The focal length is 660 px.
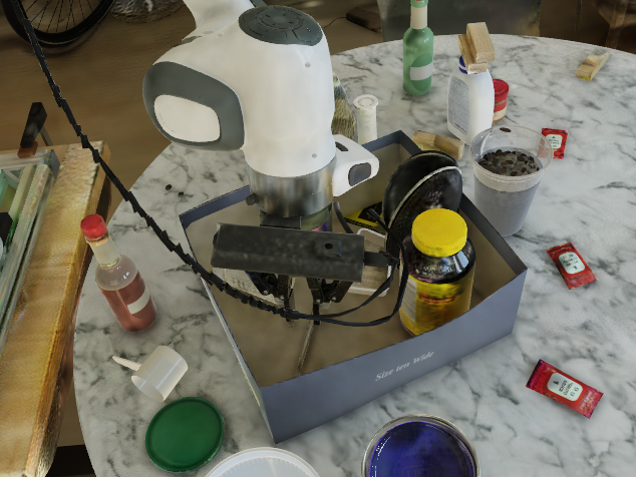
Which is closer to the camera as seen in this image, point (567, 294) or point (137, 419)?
point (137, 419)

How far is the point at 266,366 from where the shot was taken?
2.518 ft

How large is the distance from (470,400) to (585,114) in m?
0.53

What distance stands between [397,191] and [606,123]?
398 millimetres

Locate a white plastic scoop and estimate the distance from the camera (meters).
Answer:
(159, 367), 0.731 meters

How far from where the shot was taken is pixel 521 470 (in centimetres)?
66.2

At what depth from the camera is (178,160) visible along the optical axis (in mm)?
1040

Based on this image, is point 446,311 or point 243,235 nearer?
point 243,235

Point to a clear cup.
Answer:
(491,195)

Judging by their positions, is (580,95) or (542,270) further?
(580,95)

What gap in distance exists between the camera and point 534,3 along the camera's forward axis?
1.68 metres

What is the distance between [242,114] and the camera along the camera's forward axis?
0.57m

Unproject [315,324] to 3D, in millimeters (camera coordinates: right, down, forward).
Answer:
(-3, 100, 765)

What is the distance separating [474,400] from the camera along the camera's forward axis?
2.355 feet

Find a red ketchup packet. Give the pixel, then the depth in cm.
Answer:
[586, 399], 69.9 cm

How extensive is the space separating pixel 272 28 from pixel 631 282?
542mm

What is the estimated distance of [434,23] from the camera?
1.72m

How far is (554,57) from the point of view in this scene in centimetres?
112.7

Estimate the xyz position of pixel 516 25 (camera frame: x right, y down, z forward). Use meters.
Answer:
(0.505, -0.544, 1.699)

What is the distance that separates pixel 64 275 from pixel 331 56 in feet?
1.98
